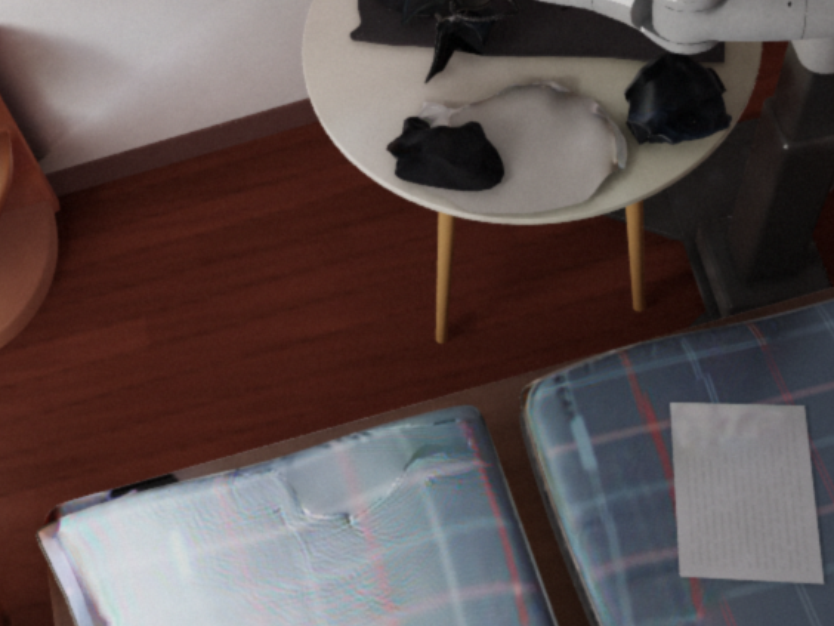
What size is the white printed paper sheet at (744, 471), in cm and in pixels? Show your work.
Actual span ~ 29.4 cm
Opposite edges: (741, 404), (751, 579)
Span in the image = sqrt((751 - 741)**2 + (579 - 404)**2) = 175 px
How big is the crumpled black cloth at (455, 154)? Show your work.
Actual span ~ 19.6 cm
Opposite edges: (386, 150), (501, 158)
Span in the image = sqrt((501 - 386)**2 + (158 - 150)**2) = 115 px
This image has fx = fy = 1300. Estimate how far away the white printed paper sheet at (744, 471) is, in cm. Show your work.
Distance from the camera = focal length * actual span / span in the image = 1300 * 29.4 / 175 = 218.4 cm
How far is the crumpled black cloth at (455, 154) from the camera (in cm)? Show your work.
Distance from the camera = focal length * actual span / span in the image = 1300 * 19.6 / 115 = 221.6 cm
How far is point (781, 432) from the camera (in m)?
2.115
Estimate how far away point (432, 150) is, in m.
2.202
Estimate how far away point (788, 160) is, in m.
2.309
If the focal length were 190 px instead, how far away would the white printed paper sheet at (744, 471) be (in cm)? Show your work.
Distance from the camera = focal length * actual span / span in the image = 190 * 29.4 / 175 = 31.9 cm
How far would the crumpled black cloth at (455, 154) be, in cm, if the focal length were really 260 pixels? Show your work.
Distance from the camera = focal length * actual span / span in the image = 260 * 19.6 / 115 = 44.3 cm
